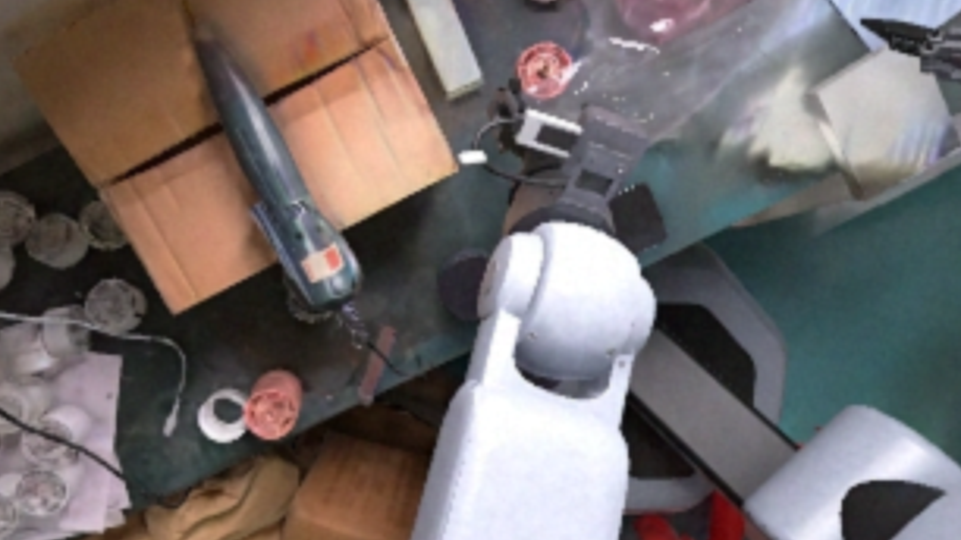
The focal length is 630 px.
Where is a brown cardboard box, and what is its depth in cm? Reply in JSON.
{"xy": [193, 186], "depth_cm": 50.7}
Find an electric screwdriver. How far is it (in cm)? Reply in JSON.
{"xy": [296, 230], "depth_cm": 47.9}
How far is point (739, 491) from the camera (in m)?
0.940
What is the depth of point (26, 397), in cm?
66.0
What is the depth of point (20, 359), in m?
0.650
